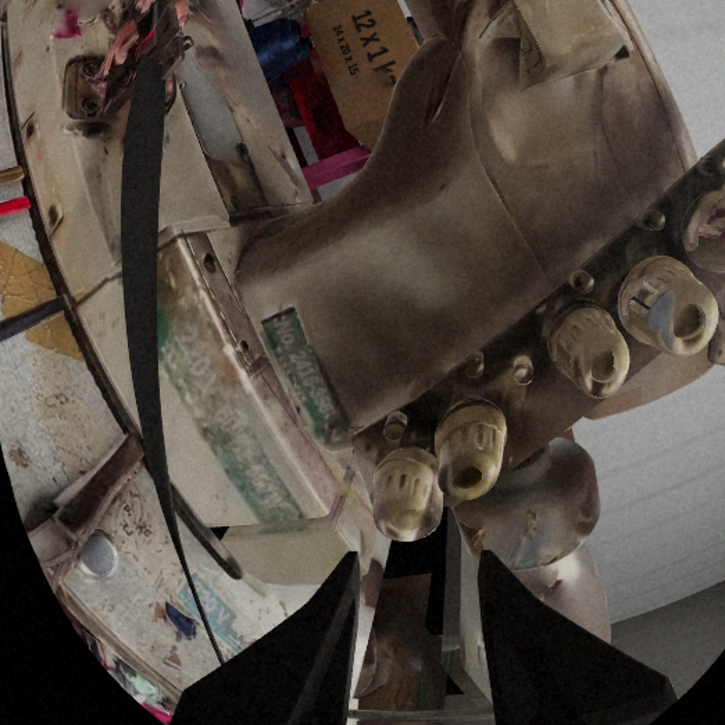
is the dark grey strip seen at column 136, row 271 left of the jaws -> Yes.
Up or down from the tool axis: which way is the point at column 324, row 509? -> In the tool frame, the vertical direction toward the point at column 324, row 509 is down.
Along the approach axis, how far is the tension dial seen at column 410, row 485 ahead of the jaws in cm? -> 3 centimetres in the pointing direction.
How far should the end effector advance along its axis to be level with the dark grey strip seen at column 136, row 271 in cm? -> 4 centimetres from the fingertips.
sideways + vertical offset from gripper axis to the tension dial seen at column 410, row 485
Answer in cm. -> Jog 0 centimetres to the left and 1 centimetre up.
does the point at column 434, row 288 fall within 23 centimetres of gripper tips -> Yes.
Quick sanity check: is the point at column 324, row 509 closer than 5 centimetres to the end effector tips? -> No.
